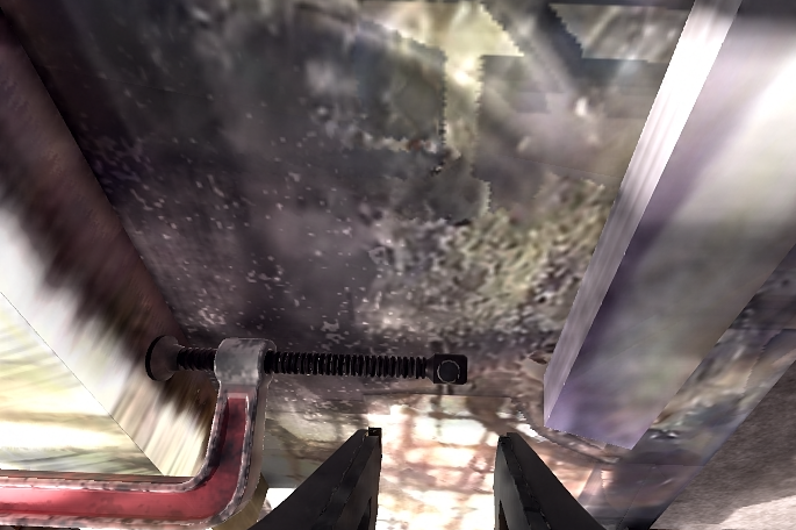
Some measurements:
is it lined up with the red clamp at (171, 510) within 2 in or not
No
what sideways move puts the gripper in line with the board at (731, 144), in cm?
Right 7 cm
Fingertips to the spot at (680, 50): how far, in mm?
111 mm
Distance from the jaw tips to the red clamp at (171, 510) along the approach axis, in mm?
34 mm
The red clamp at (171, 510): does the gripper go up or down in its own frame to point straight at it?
Down
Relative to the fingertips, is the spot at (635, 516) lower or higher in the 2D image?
Lower
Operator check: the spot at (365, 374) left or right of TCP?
Left
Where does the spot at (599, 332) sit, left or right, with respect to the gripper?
Right
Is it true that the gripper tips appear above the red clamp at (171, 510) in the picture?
Yes
